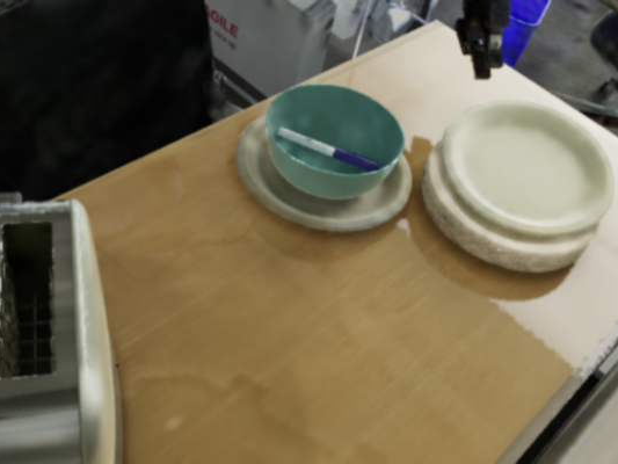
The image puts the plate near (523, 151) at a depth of 97.4 centimeters.
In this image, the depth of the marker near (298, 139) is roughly 92.5 centimeters.
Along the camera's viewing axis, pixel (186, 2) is 105.5 centimeters out.
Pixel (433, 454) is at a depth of 71.0 centimeters.
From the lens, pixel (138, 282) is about 78.2 centimeters away.
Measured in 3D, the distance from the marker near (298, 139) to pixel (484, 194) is 24.0 centimeters.
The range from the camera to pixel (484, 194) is 92.6 centimeters.
